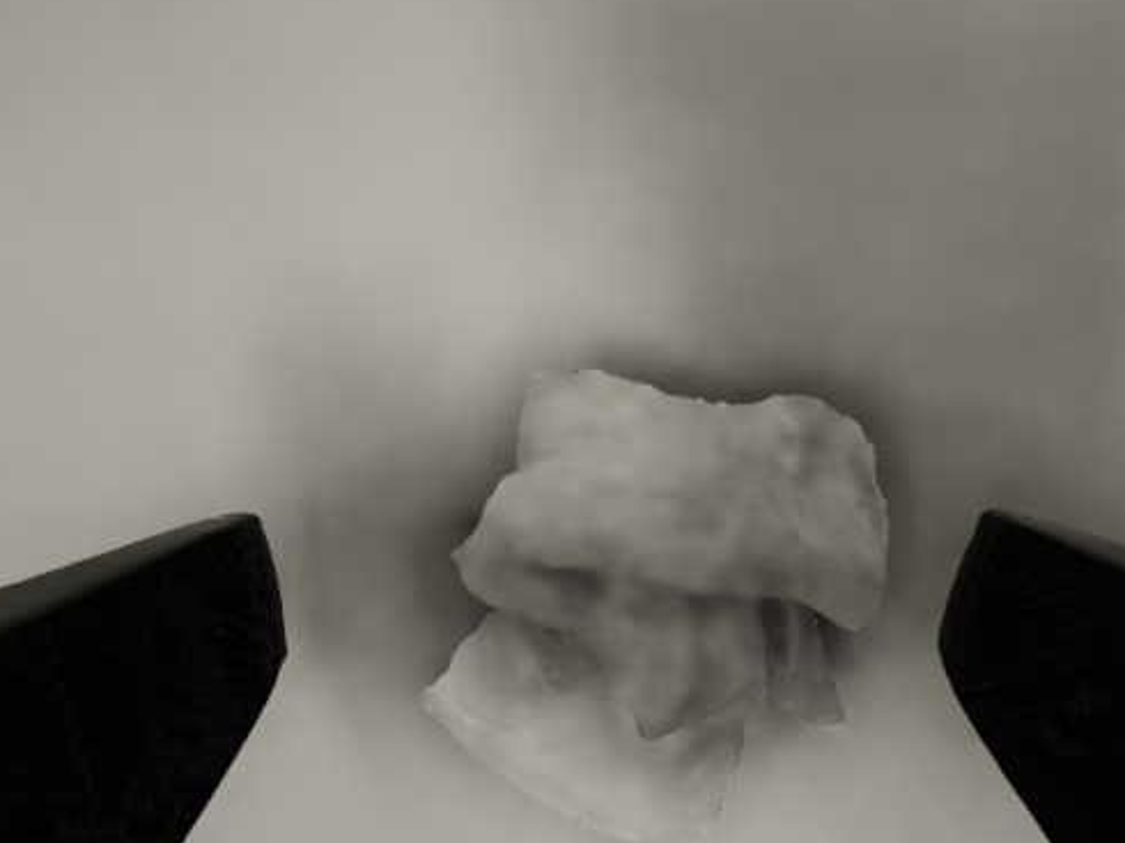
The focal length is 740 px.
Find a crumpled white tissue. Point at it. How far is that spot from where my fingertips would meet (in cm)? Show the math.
Where the fingertips would meet: pixel (614, 575), depth ≈ 9.4 cm
Crumpled white tissue: pixel (623, 557), depth ≈ 9.3 cm
Ahead = object depth − fingertip depth = 9.3 − 9.4 = -0.1 cm
Right of the fingertips ≈ 0.1 cm
Down from the fingertips ≈ -0.2 cm
Total distance = √(ahead² + right² + down²) = √((-0.1)² + 0.1² + (-0.2)²) = 0.2 cm
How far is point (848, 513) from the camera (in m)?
0.082
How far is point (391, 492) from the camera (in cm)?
10.4
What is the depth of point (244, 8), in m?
0.083
